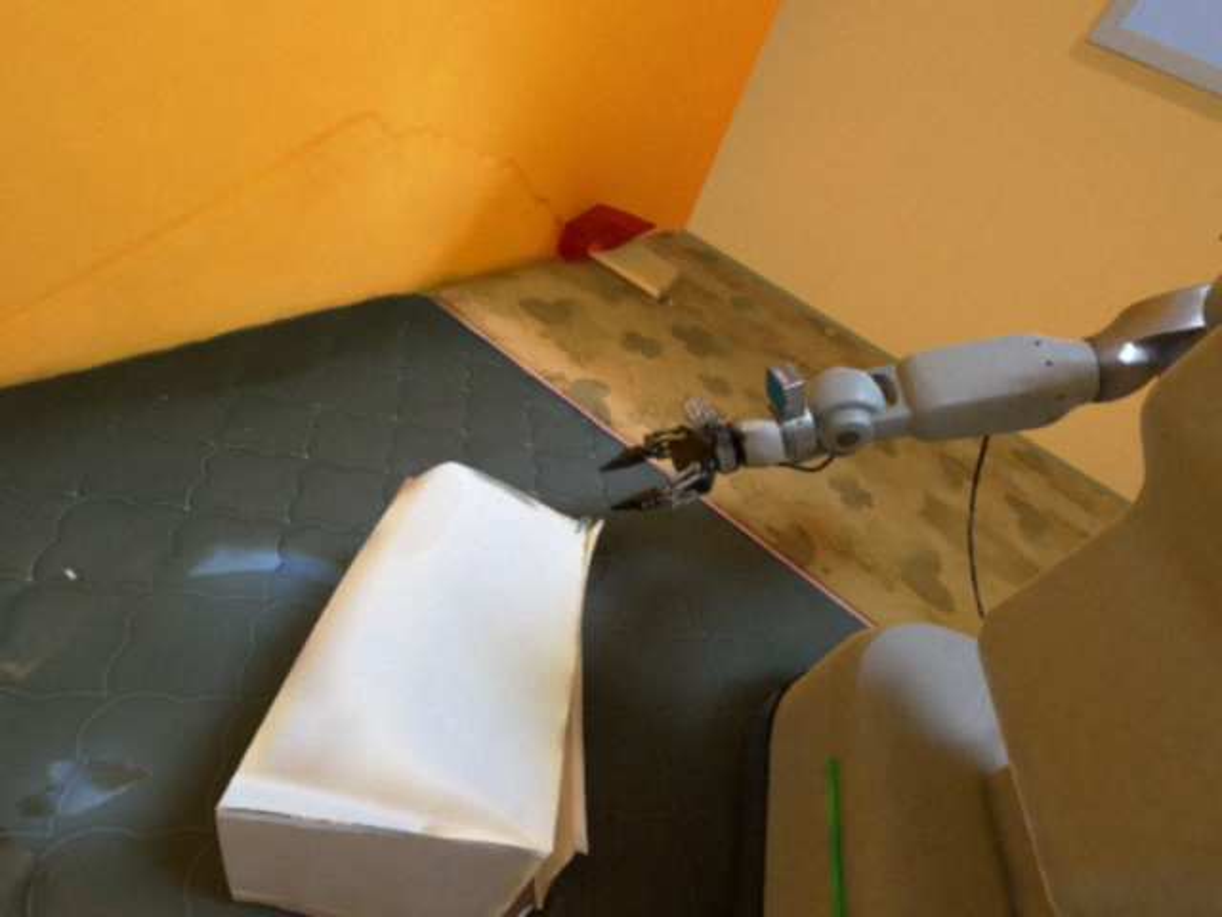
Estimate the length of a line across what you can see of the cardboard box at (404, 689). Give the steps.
True size ≈ 21.4 cm
Opposite edges: (282, 684), (582, 698)
Apparent size = sqrt((582 - 282)^2 + (698 - 684)^2) = 300 px
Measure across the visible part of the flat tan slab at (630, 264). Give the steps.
True size ≈ 21.2 cm
Opposite edges: (608, 250), (668, 290)
Apparent size = sqrt((668 - 608)^2 + (290 - 250)^2) = 72 px
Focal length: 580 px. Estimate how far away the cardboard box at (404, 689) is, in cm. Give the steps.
Distance = focal length * true size / apparent size = 580 * 21.4 / 300 = 41.4 cm
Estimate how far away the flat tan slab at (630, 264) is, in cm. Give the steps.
Distance = focal length * true size / apparent size = 580 * 21.2 / 72 = 170.8 cm
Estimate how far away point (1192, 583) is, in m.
0.27
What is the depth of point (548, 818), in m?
0.39
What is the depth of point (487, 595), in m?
0.49
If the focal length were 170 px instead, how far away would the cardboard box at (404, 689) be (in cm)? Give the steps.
Distance = focal length * true size / apparent size = 170 * 21.4 / 300 = 12.1 cm
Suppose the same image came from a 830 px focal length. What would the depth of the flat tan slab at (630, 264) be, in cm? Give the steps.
Distance = focal length * true size / apparent size = 830 * 21.2 / 72 = 244.4 cm
